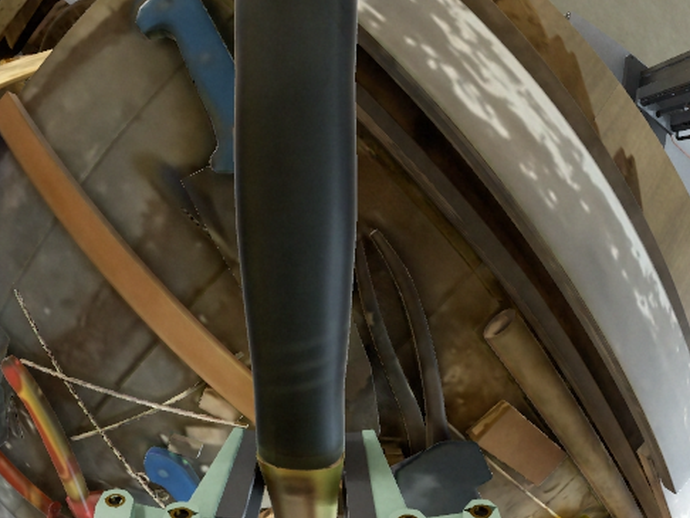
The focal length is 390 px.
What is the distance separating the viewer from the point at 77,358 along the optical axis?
0.636 ft

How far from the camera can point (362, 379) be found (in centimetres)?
19.6

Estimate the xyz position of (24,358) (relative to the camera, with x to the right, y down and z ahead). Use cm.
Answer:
(-21.2, 7.2, 19.2)

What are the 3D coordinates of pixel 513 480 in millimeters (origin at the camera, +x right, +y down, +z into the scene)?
(115, 152, 219)

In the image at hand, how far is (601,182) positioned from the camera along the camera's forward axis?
0.130 metres

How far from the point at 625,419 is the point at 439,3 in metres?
0.233

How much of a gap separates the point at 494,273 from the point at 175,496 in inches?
9.18

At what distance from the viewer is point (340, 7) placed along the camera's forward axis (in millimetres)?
79

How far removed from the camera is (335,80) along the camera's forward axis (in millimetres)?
83

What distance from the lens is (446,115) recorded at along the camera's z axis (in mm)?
125

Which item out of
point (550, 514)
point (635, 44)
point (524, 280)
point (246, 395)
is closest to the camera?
point (524, 280)

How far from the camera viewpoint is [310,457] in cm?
10.7

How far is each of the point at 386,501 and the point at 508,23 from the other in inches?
7.56

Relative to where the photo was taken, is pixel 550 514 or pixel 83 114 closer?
pixel 83 114

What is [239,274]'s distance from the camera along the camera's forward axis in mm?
187

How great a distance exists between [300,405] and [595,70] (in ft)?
0.834

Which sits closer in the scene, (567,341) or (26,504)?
(567,341)
